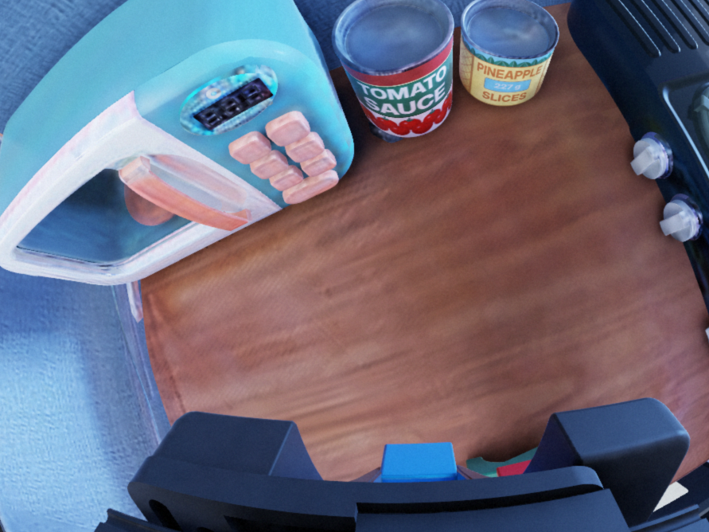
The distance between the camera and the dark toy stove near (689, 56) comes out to 17 cm.
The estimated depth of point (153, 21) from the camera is 13 cm.
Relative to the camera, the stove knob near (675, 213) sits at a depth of 19 cm.
